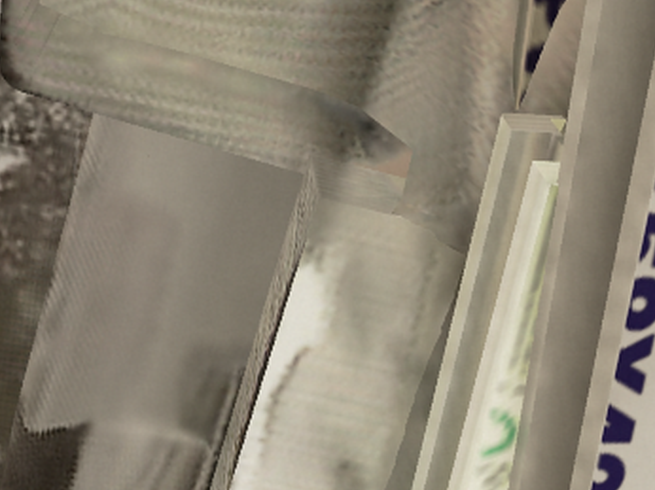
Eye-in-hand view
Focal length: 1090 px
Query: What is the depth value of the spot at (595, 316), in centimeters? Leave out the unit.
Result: 21.3
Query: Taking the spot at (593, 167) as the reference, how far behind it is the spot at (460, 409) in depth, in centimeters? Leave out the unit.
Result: 6.4
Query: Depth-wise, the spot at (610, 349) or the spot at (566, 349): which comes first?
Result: spot at (610, 349)
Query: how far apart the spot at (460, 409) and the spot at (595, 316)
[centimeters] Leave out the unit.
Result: 6.0
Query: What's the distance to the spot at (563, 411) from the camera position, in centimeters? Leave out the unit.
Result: 22.3
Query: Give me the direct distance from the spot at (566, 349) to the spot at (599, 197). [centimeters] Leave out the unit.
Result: 3.3
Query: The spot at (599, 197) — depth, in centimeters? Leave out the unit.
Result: 20.2
